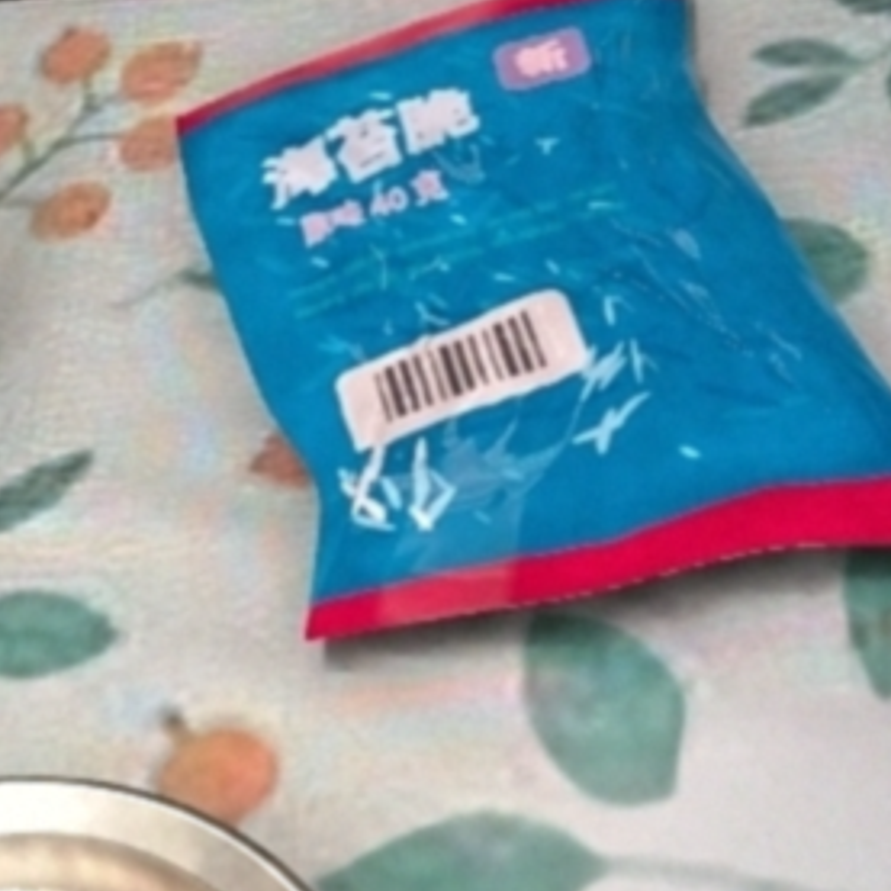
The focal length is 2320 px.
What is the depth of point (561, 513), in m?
0.422
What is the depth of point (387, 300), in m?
0.458
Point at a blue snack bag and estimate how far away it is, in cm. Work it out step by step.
Position in the image: (435, 294)
Endpoints: (260, 395), (800, 251)
Apparent span = sqrt((800 - 260)^2 + (395 - 251)^2) = 559 px
Real span: about 11.0 cm
Distance from the camera = focal length * real span / apparent span = 2320 * 11.0 / 559 = 45.7 cm
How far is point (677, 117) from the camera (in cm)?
48.9
